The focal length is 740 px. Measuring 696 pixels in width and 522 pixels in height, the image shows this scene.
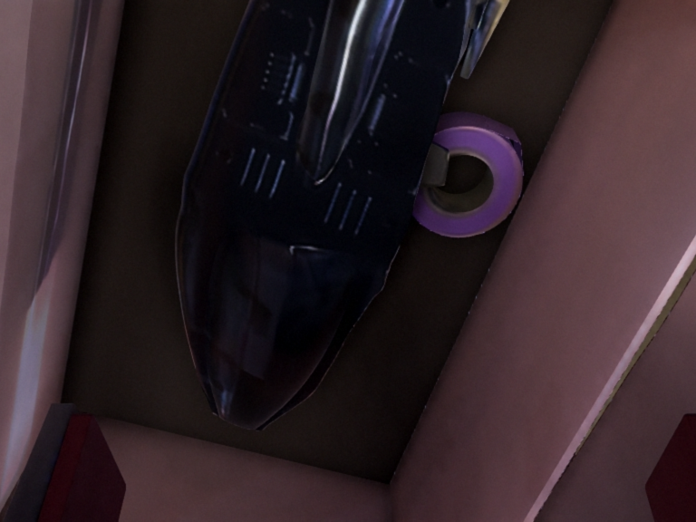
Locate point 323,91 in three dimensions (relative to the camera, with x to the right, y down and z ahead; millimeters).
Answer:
(-8, -56, 242)

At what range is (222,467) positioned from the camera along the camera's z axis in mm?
345

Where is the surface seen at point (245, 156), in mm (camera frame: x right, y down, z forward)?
(-36, -37, 260)

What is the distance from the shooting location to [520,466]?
0.228m

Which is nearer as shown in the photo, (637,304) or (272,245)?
(637,304)

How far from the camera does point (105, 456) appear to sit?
0.118 meters

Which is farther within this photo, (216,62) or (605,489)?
(216,62)

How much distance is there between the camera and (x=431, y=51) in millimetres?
228

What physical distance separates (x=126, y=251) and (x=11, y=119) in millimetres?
143

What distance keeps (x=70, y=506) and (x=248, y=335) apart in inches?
6.93

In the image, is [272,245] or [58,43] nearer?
[58,43]

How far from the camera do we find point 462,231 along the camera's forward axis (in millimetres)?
280

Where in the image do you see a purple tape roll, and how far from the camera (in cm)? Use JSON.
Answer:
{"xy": [507, 162], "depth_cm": 26.6}

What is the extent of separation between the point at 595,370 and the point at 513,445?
5.1cm

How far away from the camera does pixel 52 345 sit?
29.9cm

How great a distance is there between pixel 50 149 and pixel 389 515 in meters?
0.227

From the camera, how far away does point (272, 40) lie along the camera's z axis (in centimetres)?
24.0

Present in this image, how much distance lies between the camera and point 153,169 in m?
0.288
